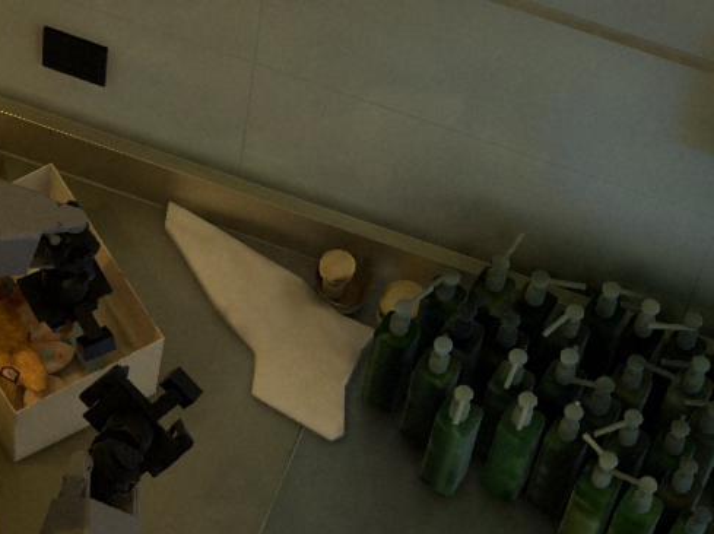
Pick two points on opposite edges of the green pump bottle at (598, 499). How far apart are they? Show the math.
Physical size ≈ 5.3 cm
Endpoints: (572, 493), (613, 503)
Size in pixels = sqrt((613 - 572)^2 + (503 - 493)^2) = 42 px
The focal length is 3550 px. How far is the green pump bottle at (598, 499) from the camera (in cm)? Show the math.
Distance = focal length * physical size / size in pixels = 3550 * 5.3 / 42 = 448.0 cm
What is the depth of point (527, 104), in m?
4.26
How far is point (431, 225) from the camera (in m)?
4.57
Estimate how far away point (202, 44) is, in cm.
439.3
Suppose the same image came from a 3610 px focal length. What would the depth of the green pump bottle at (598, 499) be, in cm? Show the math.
Distance = focal length * physical size / size in pixels = 3610 * 5.3 / 42 = 455.5 cm
